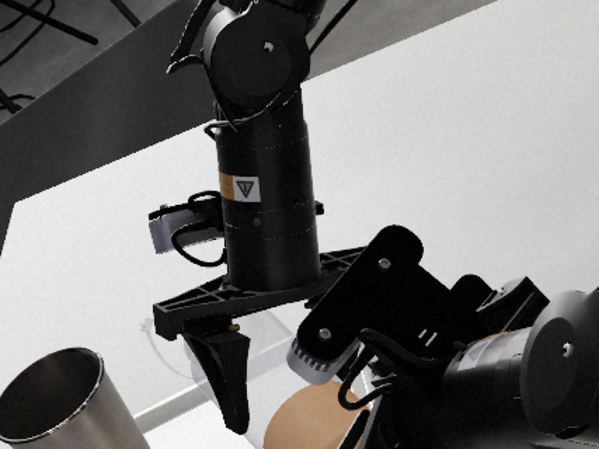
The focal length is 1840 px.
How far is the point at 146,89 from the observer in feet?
9.718

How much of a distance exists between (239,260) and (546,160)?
13.54 inches

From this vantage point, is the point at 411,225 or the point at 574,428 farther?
the point at 411,225

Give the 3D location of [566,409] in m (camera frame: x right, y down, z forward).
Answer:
(0.103, 0.072, 0.719)

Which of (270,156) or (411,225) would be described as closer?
(270,156)

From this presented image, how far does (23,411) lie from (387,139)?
415 millimetres

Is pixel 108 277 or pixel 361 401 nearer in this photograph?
pixel 361 401

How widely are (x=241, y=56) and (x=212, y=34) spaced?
0.108ft

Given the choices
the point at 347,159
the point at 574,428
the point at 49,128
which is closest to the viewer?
the point at 574,428

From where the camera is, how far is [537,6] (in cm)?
155.6

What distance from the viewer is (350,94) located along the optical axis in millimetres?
1594

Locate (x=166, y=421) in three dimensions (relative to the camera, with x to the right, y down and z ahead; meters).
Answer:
(-0.098, 0.145, 1.351)

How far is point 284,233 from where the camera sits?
1114mm

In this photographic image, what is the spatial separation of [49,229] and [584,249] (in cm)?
57.4

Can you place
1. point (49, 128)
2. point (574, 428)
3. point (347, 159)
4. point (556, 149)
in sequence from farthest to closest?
point (49, 128), point (347, 159), point (556, 149), point (574, 428)

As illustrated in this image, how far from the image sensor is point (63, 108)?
10.019 feet

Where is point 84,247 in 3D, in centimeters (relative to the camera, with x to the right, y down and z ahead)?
(-18.8, 2.0, 161.2)

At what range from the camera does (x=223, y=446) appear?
1.296 metres

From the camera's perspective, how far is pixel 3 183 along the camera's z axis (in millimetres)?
2951

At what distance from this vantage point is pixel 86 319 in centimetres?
152.0

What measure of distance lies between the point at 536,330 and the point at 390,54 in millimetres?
884

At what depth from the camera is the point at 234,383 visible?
113.2 cm

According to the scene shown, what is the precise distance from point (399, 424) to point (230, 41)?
308mm
